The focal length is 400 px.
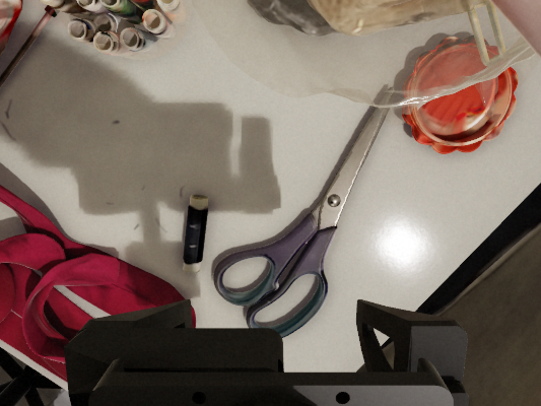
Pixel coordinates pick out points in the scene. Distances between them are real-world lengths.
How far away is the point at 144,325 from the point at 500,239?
1.009m

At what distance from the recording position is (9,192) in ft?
0.955

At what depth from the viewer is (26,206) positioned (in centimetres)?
29.8

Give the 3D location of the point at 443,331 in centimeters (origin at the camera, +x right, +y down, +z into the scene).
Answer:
(6.0, 4.4, 13.8)

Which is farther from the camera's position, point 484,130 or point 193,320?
point 193,320

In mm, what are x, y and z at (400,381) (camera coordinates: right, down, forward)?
(36, 50, 112)

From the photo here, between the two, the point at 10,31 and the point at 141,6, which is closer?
the point at 141,6

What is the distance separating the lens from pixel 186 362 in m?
0.123

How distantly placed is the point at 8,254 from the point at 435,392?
312 mm

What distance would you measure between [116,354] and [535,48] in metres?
0.211

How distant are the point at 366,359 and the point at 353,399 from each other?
88mm

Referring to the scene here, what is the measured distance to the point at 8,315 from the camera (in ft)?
1.114

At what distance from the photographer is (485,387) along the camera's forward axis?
0.617m

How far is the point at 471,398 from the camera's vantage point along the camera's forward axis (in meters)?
0.621

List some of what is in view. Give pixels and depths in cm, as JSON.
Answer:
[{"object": "black thread spool", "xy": [197, 225], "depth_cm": 30.8}, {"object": "thin dark stick", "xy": [10, 66], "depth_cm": 29.4}, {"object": "red scalloped round lid", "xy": [455, 126], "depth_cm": 30.1}]

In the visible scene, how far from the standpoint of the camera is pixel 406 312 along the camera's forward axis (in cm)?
16.3

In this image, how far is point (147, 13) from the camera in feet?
0.784

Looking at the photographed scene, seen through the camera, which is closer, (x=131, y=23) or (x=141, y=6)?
(x=141, y=6)
